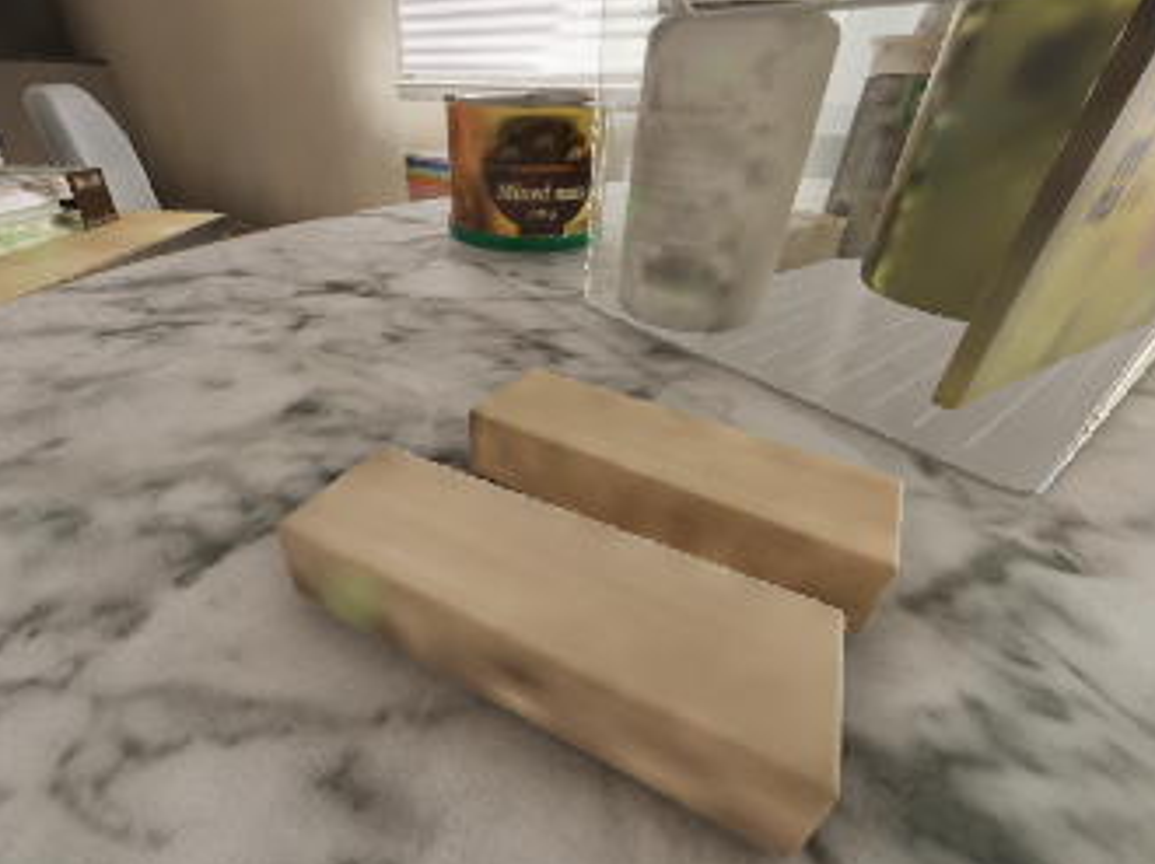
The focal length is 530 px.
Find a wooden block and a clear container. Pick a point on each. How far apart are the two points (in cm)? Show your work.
Wooden block: at (470, 596), depth: about 6.7 cm
Clear container: at (887, 190), depth: about 11.0 cm
Gap across the image: about 10.9 cm
Depth gap = 11.0 - 6.7 = 4.3 cm
Straight-line distance = sqrt(gap across the image^2 + depth gap^2) = sqrt(10.9^2 + 4.3^2) = 11.7 cm
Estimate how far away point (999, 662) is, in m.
0.079
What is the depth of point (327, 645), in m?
0.079
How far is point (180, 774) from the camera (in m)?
0.064
